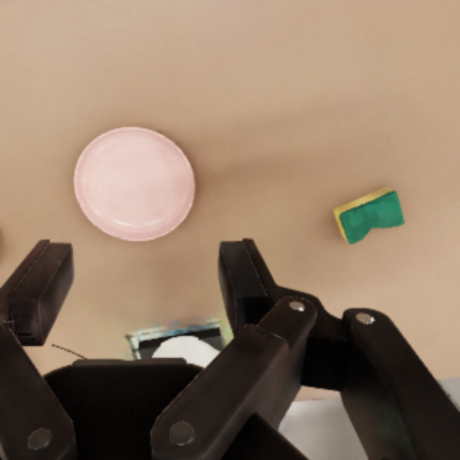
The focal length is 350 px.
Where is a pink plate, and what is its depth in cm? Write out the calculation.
Location: (117, 165)
Edges: (74, 184), (194, 184)
Apparent span = 194 - 74 = 120 px
True span ≈ 19.9 cm
Depth = focal length · true span / apparent span = 350 · 19.9 / 120 = 58.0 cm
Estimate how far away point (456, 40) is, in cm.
52.7
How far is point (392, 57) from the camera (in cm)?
53.5
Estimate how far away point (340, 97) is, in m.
0.557
